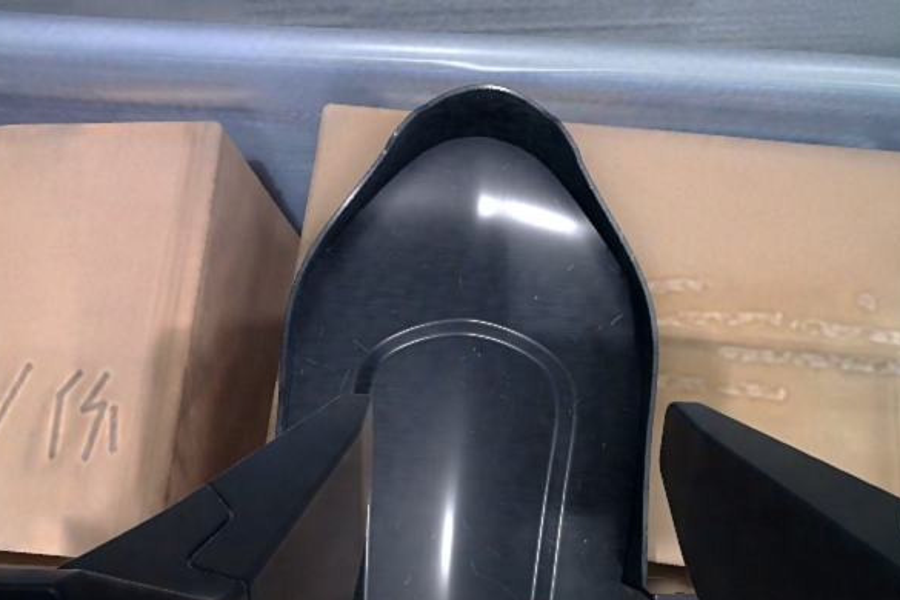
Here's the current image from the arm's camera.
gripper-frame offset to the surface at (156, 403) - Left by 11.2 centimetres, down by 7.5 centimetres, forward by 15.3 centimetres
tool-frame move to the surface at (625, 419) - Right by 5.4 centimetres, down by 7.6 centimetres, forward by 14.6 centimetres
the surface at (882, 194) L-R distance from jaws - Right by 15.8 centimetres
